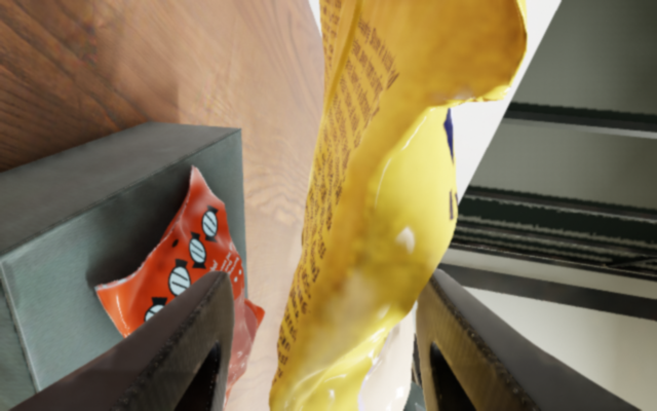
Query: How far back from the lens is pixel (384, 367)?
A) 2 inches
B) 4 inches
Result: B
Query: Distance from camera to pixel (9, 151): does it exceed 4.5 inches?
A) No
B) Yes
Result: B
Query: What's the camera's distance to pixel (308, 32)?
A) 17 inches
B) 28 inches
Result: B
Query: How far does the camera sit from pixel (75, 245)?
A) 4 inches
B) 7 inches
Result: B
